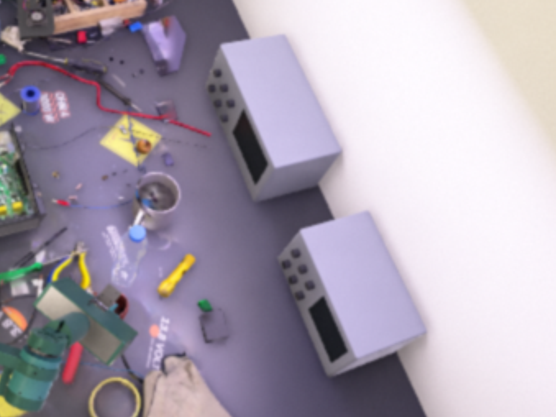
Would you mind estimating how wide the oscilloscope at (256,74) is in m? 0.22 m
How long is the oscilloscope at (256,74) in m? 0.34 m
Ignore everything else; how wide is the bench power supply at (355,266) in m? 0.21 m
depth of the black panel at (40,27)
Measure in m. 1.56 m
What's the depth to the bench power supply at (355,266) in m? 1.36 m
